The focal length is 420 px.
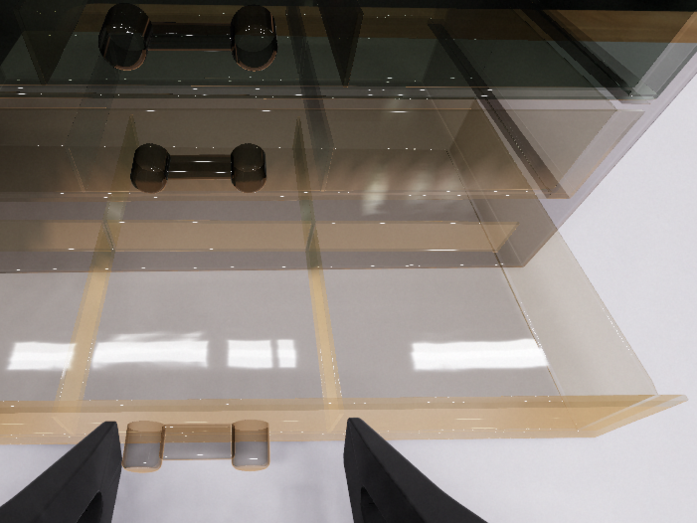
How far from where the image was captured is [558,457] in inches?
5.49

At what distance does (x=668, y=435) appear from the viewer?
0.153 meters

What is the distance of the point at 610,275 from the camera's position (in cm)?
19.0

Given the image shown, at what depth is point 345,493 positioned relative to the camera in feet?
0.384

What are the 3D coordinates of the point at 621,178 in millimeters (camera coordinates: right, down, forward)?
(114, -39, 232)

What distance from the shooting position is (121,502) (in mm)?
99

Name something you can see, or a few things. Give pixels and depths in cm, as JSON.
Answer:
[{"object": "brown drawer box", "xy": [257, 70], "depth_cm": 8.2}]

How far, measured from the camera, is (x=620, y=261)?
19.6cm

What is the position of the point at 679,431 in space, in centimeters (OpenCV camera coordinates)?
(8.9, 5.0, 15.5)

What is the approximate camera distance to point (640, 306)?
184 millimetres

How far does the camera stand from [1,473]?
94 mm

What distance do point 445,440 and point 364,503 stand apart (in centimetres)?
4.4
